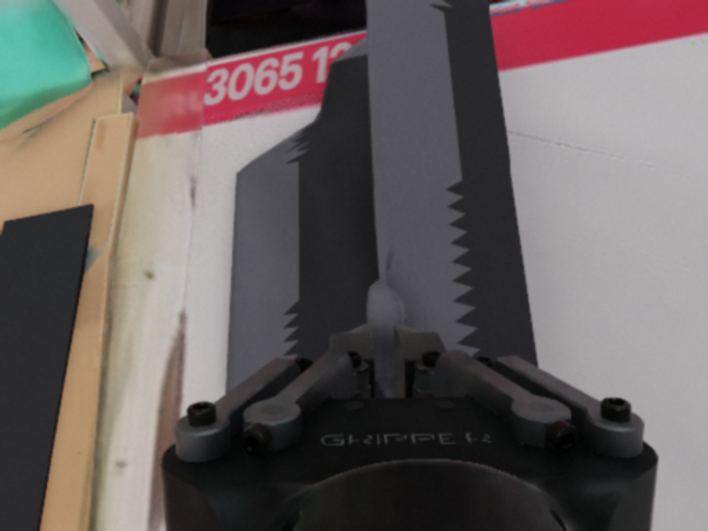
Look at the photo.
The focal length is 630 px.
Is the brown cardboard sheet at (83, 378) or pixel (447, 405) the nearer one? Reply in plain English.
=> Pixel (447, 405).
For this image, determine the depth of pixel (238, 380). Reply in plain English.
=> 0.397 m.
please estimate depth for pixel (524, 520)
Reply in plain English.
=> It's about 0.081 m away.
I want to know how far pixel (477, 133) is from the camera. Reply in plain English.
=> Its depth is about 0.320 m.
